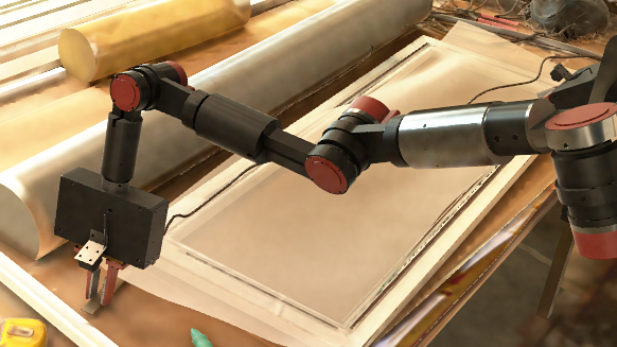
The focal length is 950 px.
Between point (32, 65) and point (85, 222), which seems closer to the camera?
point (85, 222)

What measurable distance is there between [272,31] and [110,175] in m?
0.976

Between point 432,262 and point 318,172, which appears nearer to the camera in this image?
point 318,172

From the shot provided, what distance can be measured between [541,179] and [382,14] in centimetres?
54.7

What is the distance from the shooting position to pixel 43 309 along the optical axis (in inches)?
49.11

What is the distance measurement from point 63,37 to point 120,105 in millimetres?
686

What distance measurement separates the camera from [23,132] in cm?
165.7

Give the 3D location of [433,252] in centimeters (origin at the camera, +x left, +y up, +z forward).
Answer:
(-19.1, -12.0, 146.1)

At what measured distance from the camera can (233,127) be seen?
44.86 inches

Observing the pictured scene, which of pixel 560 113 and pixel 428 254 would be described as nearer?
pixel 560 113

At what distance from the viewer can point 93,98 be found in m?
1.783

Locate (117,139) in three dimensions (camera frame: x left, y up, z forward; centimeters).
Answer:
(24.1, 4.3, 119.8)

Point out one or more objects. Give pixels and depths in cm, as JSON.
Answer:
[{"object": "yellow tape measure", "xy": [14, 333], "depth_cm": 121.1}, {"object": "yellow roll", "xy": [144, 33], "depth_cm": 187.0}, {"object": "grey roll", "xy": [366, 32], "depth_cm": 198.4}]

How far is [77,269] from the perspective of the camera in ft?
4.501

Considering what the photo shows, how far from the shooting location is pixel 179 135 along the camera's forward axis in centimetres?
155.0

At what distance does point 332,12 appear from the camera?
1.956 meters

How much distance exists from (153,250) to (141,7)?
803 mm

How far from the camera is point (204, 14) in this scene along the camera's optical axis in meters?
1.989
